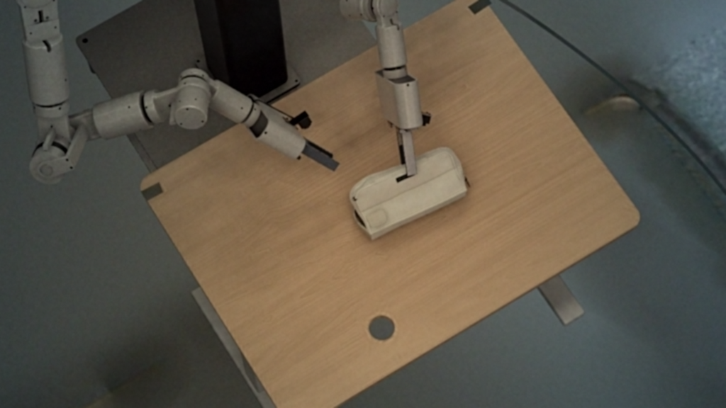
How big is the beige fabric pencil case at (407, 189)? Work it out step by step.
Real size: about 23.1 cm
Edge pixels: (353, 215), (460, 165)
Size in the image = sqrt((460 - 353)^2 + (215 - 165)^2) = 118 px
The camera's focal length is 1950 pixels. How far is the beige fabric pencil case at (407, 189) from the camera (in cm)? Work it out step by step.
Depth = focal length * real size / size in the image = 1950 * 23.1 / 118 = 381.7 cm
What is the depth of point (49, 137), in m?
3.531
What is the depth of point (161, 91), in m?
4.328
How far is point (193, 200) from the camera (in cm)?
381.5
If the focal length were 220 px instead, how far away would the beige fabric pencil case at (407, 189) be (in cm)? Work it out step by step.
Depth = focal length * real size / size in the image = 220 * 23.1 / 118 = 43.1 cm
